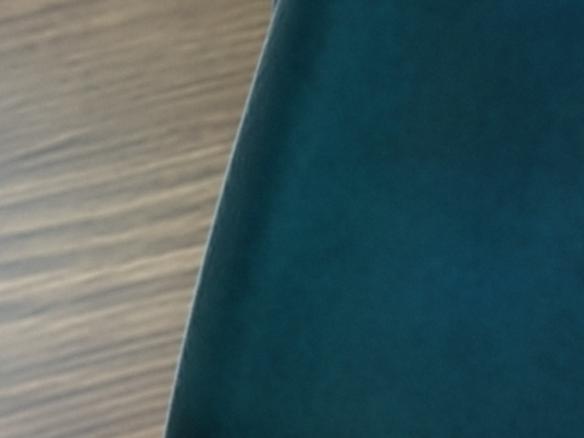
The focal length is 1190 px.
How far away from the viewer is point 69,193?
0.198 m

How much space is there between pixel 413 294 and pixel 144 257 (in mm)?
98

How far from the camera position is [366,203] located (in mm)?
106

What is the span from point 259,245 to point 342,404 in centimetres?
1.7

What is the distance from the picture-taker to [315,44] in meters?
0.103

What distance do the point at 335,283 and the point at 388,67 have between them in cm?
2.0

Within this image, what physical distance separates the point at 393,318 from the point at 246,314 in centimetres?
1.3

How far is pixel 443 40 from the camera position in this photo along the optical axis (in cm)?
10.2

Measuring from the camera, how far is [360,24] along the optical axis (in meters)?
0.101

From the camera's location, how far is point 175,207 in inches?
7.78

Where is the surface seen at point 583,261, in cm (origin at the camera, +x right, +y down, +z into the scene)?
(2.5, 0.4, 10.3)

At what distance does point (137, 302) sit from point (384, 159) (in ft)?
0.329

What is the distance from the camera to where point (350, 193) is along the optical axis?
0.105 metres

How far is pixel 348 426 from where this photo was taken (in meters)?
0.109

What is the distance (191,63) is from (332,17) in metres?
0.099

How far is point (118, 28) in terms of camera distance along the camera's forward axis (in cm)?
19.9

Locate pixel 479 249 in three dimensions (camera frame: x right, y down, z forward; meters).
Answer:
(0.016, 0.003, 0.105)

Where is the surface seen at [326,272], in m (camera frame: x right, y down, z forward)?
(0.003, 0.005, 0.107)
